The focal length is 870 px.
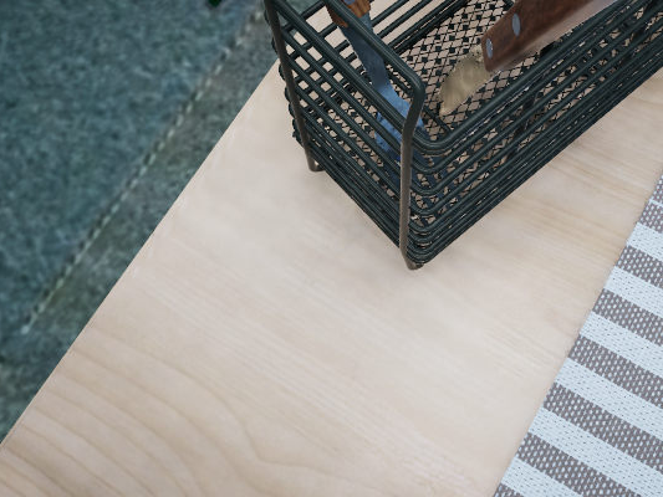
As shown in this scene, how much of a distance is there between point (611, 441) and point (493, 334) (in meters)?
0.060

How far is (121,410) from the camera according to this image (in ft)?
1.136

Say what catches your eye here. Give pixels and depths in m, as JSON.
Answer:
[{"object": "knife", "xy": [513, 41], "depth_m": 0.236}]

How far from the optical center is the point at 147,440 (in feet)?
1.119

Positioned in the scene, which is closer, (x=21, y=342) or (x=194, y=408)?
(x=194, y=408)

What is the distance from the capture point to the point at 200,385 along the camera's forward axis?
0.348 m

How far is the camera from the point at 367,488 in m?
0.328

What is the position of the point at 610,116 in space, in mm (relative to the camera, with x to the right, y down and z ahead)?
(124, -59, 384)

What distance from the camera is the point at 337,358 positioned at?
1.145 ft

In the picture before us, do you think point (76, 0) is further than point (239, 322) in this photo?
Yes

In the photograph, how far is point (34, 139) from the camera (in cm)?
118.4

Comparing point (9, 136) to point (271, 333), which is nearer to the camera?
point (271, 333)

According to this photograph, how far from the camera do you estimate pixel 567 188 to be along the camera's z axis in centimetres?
37.2

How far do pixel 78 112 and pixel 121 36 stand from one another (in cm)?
13.3

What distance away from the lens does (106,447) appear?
34.1 centimetres

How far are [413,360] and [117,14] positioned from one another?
104.7 centimetres

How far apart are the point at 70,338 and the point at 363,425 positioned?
805 millimetres

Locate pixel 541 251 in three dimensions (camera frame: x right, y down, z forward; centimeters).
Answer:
(8.8, 0.1, 36.1)
